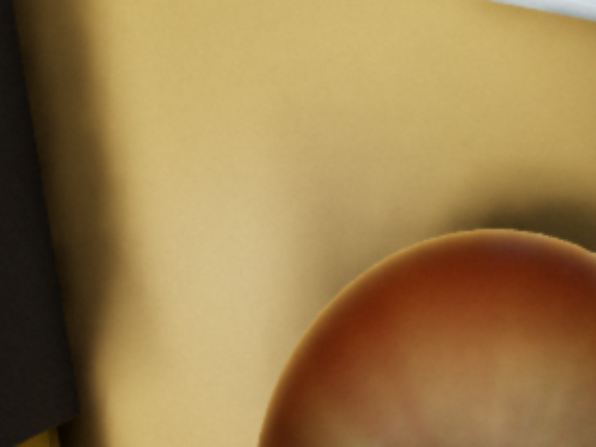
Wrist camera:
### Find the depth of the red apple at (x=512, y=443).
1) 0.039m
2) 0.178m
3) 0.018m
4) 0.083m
4) 0.083m

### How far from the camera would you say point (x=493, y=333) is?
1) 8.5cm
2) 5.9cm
1) 8.5cm

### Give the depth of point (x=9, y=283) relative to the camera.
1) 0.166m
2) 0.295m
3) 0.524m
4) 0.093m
1) 0.166m

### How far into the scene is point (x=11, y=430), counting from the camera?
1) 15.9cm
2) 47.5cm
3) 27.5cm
1) 15.9cm

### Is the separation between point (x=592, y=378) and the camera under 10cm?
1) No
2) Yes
2) Yes

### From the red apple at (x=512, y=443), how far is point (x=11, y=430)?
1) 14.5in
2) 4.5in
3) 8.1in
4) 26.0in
2) 4.5in

